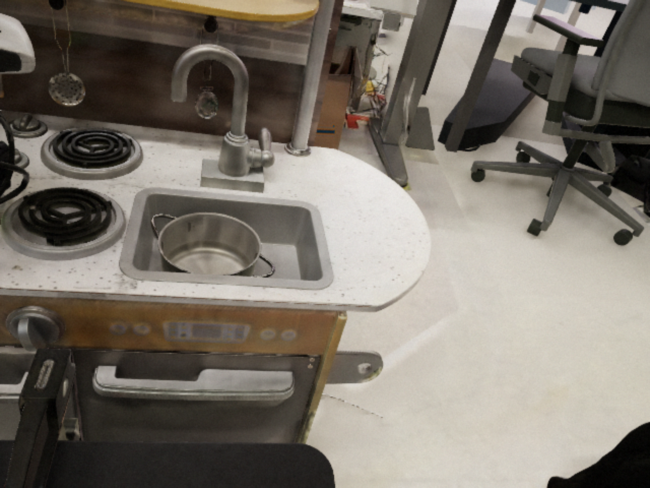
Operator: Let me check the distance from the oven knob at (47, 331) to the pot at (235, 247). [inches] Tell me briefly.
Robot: It comes to 10.2 in.
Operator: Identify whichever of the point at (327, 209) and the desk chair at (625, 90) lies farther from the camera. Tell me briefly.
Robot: I'd go with the desk chair at (625, 90).
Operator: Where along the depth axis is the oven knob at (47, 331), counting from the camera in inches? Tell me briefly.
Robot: I'd estimate 23.1 in.
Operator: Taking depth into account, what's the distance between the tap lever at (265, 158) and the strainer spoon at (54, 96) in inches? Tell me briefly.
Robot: Around 12.0 in, point to point.
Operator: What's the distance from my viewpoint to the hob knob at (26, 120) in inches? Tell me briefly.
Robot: Its depth is about 30.6 in.
